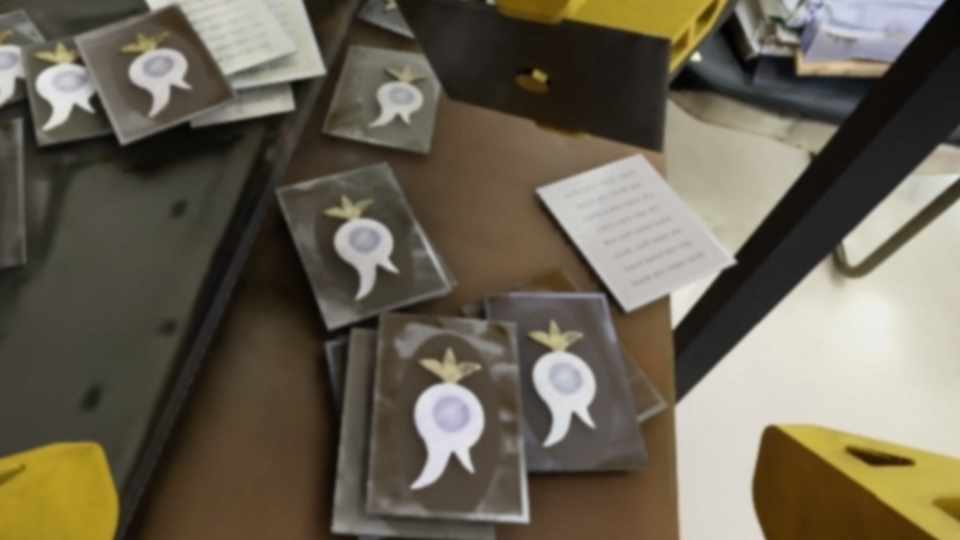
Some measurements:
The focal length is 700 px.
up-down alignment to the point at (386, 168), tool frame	22 mm down.
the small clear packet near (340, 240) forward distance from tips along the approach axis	131 mm.
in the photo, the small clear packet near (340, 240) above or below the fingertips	Above.
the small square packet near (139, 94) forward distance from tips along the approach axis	155 mm.
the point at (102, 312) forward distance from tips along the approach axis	95 mm.
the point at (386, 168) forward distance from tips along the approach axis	163 mm.
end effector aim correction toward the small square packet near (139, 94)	96 mm to the left and 8 mm up.
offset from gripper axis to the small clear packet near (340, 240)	29 mm to the left and 34 mm down.
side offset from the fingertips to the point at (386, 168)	15 mm to the left.
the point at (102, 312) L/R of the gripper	Left.
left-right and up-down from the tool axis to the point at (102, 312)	92 mm to the left and 39 mm down.
